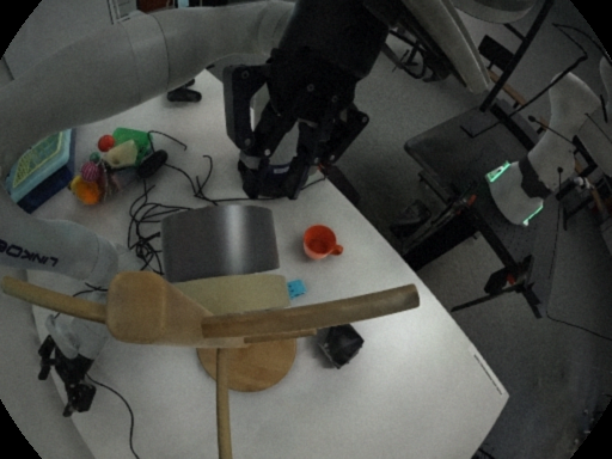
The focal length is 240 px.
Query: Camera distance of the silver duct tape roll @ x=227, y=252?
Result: Depth: 15.5 cm.
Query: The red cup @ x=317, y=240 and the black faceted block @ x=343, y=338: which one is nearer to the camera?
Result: The black faceted block is nearer.
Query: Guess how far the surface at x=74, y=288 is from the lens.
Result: Maybe 31.9 cm.
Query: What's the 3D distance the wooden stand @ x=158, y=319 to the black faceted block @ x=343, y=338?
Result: roughly 33.6 cm
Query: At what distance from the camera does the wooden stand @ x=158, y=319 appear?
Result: Roughly 4.9 cm from the viewpoint.
